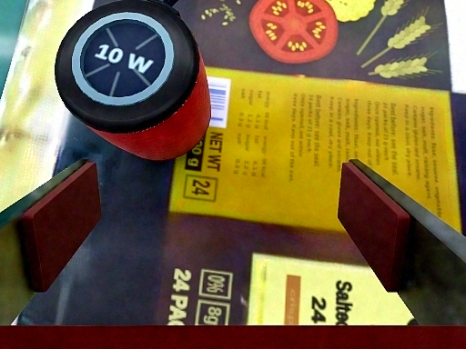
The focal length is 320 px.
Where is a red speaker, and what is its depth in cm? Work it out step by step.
Pixel: (104, 70)
Edges: (55, 59), (203, 62)
Size in pixels = √((203 − 55)² + (62 − 59)²) = 148 px
Physical size ≈ 7.4 cm
Depth = focal length × physical size ÷ size in pixels = 320 × 7.4 ÷ 148 = 16.0 cm
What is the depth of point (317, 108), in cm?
24.2
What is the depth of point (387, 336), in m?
0.036
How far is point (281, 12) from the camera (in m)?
0.264
